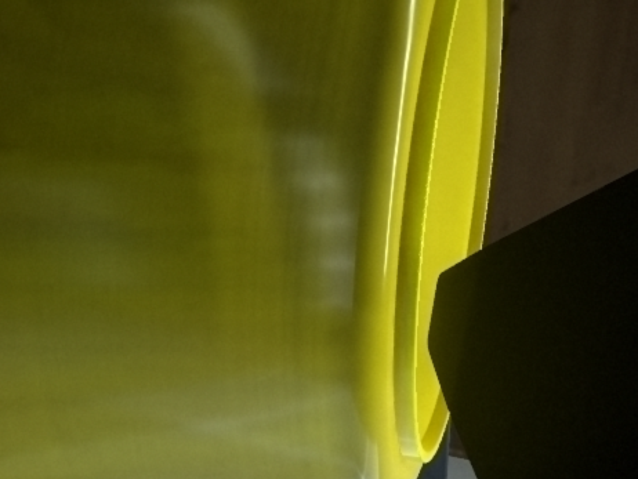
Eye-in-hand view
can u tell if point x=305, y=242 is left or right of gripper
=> right
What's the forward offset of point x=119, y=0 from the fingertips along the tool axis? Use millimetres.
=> 22 millimetres
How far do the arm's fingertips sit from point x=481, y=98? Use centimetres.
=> 12.3 centimetres
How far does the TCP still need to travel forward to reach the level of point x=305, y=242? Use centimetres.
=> 0.6 centimetres
